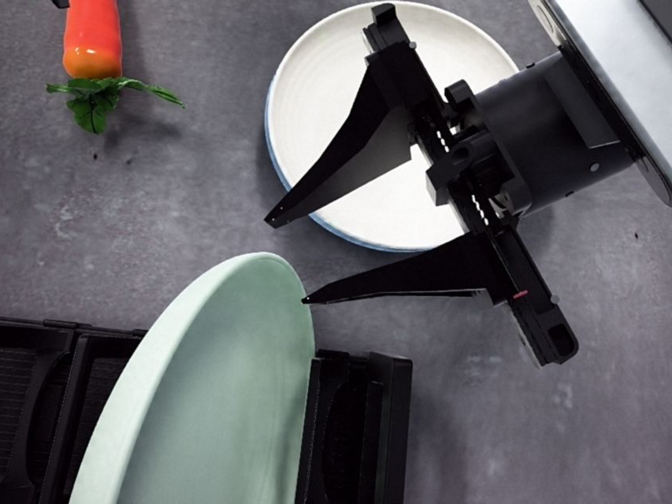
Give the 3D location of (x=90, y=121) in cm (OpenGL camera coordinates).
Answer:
(-17.7, 9.4, -32.1)

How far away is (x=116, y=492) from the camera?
11.2 cm

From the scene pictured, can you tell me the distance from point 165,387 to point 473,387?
233 millimetres

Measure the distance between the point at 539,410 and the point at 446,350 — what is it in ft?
0.272

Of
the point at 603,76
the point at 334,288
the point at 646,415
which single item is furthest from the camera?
the point at 646,415

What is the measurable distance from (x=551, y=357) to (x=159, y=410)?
0.153m

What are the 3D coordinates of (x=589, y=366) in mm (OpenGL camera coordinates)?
(198, -89, -339)

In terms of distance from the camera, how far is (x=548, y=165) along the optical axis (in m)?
0.164

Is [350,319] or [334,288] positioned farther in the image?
[350,319]

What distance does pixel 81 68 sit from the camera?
313 mm

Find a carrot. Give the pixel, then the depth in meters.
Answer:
(96, 62), 0.313 meters

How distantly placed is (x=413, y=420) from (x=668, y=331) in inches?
8.86

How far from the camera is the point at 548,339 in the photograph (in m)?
0.170

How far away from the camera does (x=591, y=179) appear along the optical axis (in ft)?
0.571

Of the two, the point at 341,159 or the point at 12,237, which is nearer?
the point at 341,159

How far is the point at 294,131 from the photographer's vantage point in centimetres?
33.3

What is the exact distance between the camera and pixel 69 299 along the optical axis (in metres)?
0.310

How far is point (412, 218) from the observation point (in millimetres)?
327
